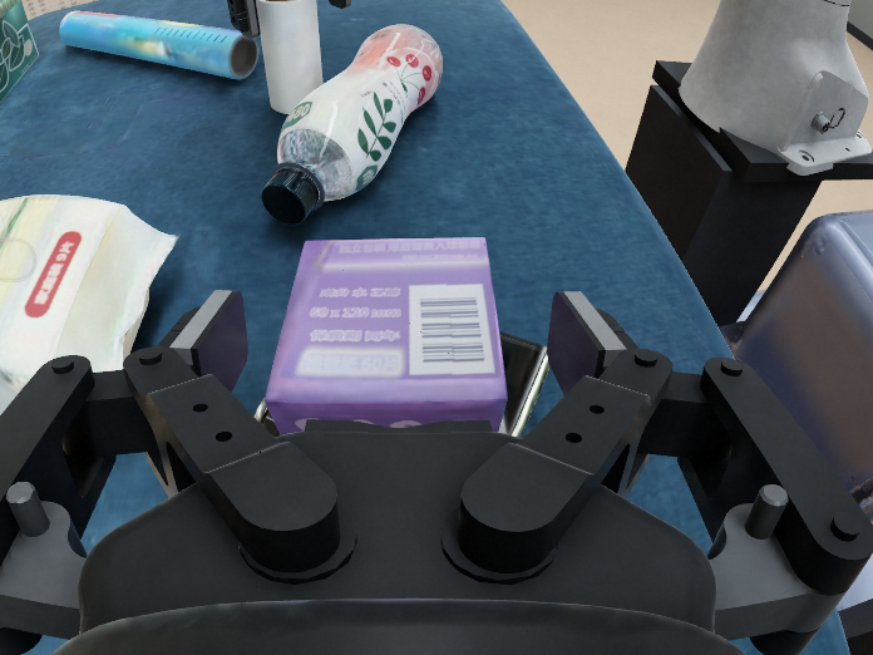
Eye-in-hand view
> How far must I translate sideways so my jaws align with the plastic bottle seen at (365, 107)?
19 mm to the left.
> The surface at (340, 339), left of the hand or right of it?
Left.
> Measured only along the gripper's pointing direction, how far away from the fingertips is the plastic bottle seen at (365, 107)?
195 mm.
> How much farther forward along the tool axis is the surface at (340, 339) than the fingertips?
9 mm.
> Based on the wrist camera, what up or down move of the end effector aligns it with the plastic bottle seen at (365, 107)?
49 mm up.
